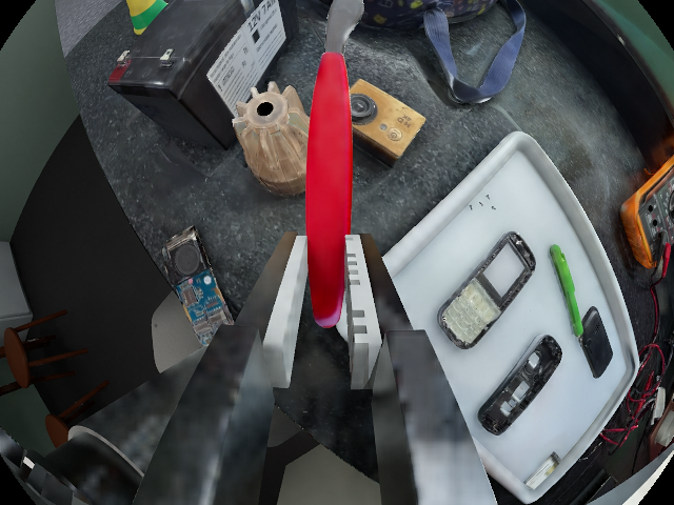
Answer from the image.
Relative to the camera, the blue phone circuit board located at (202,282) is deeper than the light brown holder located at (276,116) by 7 centimeters.
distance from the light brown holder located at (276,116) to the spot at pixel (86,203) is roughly 173 centimeters
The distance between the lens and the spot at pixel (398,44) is 21 centimeters.
